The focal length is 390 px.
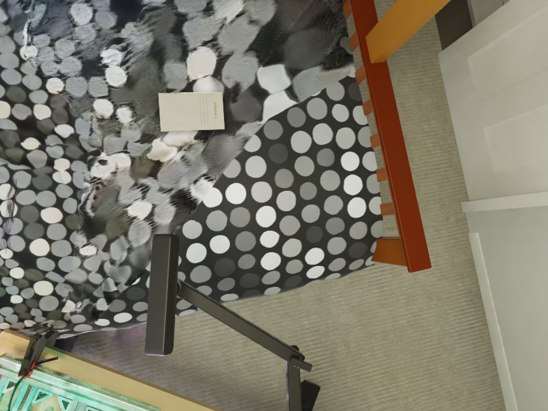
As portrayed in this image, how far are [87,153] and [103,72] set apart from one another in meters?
0.223

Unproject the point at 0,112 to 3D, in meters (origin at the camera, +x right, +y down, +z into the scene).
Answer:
(-0.704, -0.239, 0.981)

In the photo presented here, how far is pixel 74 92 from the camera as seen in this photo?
103.5cm

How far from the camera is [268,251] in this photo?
1.130 m

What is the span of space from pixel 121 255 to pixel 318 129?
645 millimetres

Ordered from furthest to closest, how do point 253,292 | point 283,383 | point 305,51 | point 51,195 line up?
point 283,383 → point 253,292 → point 305,51 → point 51,195

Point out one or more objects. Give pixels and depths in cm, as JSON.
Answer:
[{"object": "small cream rectangle", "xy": [200, 114], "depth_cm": 107.2}]

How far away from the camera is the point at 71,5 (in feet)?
3.384

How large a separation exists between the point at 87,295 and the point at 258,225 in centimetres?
49.5

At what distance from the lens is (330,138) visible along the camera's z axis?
3.741 feet

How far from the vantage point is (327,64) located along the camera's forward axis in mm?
1140

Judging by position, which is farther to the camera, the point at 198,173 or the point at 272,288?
the point at 272,288

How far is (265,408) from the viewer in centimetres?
179.2

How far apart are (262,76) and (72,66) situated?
1.695 ft

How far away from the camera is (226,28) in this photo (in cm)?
110.2

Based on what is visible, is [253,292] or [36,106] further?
[253,292]

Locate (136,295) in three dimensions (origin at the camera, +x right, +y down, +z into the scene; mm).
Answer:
(-377, 246, 1062)

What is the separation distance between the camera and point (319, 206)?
3.783 ft
